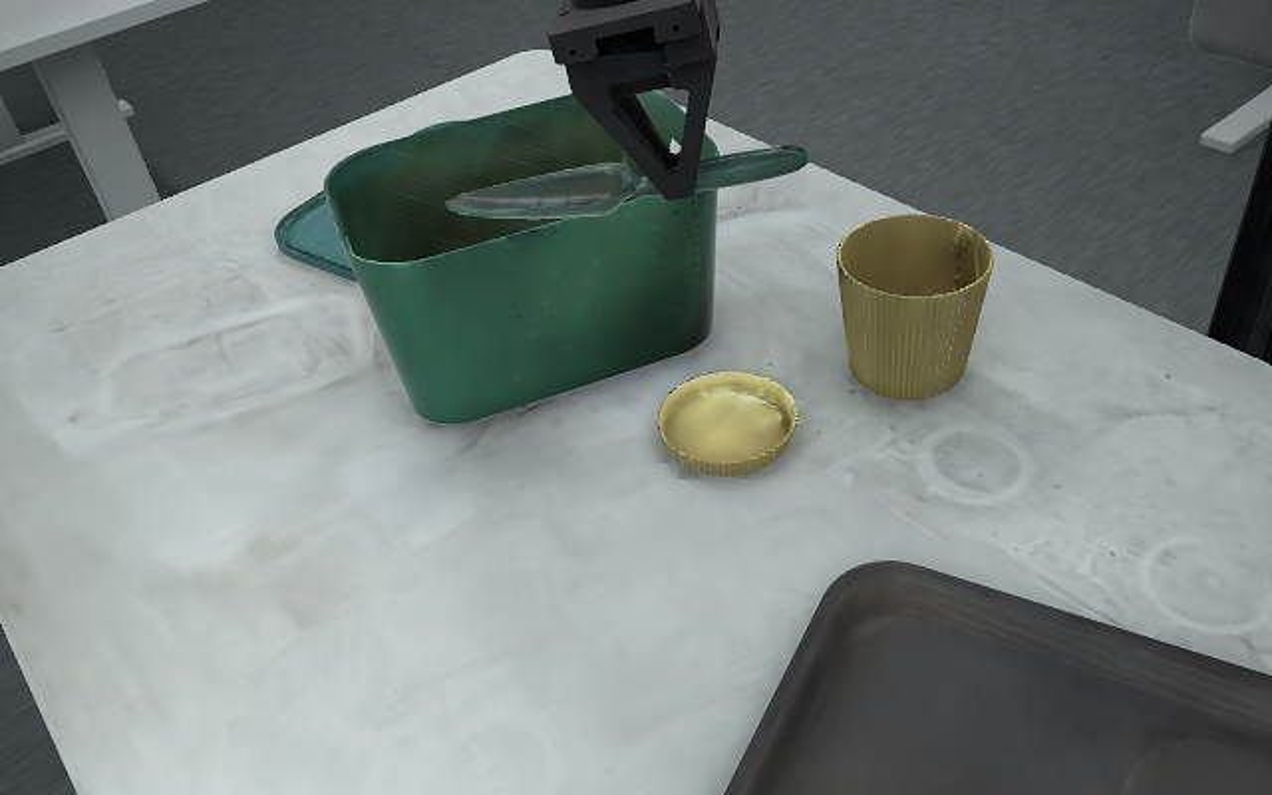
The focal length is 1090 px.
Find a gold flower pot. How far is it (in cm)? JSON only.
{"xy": [931, 265], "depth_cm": 74.2}
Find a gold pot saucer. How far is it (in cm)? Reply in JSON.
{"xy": [732, 412], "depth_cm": 73.2}
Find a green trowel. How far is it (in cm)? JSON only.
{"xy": [513, 197], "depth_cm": 57.2}
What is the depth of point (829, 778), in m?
0.525
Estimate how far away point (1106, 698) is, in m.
0.542
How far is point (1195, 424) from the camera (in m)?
0.684
